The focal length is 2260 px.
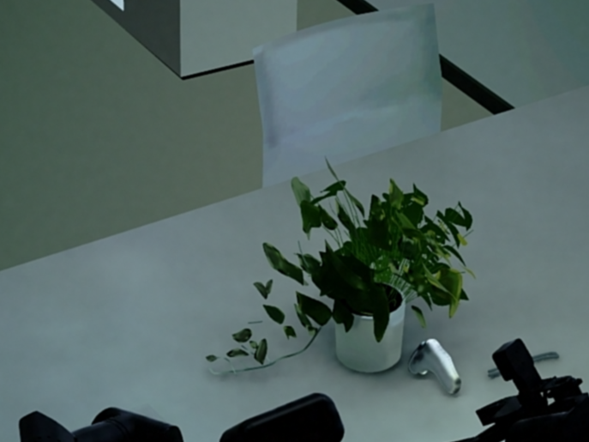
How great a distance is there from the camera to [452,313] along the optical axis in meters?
4.12

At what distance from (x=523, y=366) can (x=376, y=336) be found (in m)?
0.74

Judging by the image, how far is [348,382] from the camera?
413.3 centimetres

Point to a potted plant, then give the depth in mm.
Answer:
[356, 297], 4095 mm

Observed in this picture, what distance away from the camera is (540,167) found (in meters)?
4.84

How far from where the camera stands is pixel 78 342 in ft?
13.93

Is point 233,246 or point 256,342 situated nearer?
point 256,342

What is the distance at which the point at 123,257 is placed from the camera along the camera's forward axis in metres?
4.51

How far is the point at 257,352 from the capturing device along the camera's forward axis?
4115mm

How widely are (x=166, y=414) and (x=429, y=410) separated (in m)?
0.47

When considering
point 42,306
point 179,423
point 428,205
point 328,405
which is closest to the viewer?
point 328,405

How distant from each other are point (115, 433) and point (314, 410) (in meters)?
0.42

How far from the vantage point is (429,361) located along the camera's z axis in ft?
13.54

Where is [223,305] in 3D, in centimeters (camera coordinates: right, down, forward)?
(-13.8, 16.2, 435.9)

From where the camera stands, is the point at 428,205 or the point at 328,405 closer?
the point at 328,405

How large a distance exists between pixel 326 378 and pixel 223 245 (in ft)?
1.69

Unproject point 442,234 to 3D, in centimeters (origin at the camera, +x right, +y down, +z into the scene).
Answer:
(27.1, 2.5, 411.6)

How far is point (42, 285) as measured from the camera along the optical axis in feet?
14.50
